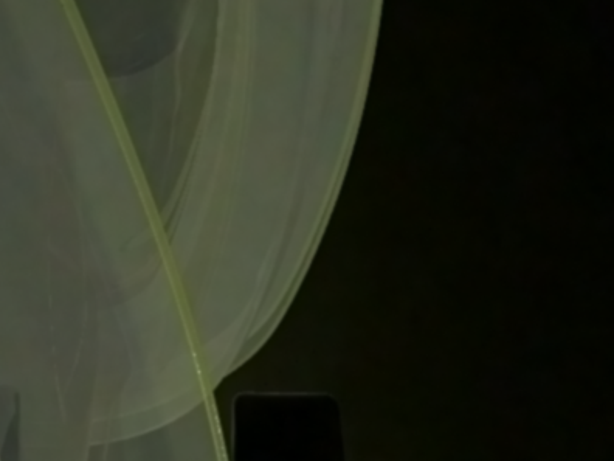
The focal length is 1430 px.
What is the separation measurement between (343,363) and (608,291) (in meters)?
0.053

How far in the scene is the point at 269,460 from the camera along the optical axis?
3.60 inches

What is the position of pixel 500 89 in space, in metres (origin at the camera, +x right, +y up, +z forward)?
(0.029, 0.021, 0.218)

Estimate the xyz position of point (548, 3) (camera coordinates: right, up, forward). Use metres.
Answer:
(0.034, 0.032, 0.206)

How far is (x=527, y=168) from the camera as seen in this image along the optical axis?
0.227 meters

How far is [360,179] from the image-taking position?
23.6 centimetres

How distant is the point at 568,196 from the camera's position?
0.754ft

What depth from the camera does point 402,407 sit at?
0.274 m

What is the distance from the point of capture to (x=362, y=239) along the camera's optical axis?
9.65 inches

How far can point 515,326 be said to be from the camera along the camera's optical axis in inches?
9.94

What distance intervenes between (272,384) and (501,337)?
47mm

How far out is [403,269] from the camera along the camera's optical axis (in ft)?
0.814

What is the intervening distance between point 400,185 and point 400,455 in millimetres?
71

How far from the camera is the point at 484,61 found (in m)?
0.215

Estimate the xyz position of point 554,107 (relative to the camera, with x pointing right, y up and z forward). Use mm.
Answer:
(37, 18, 218)

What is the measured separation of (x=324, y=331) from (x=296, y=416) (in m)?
0.169
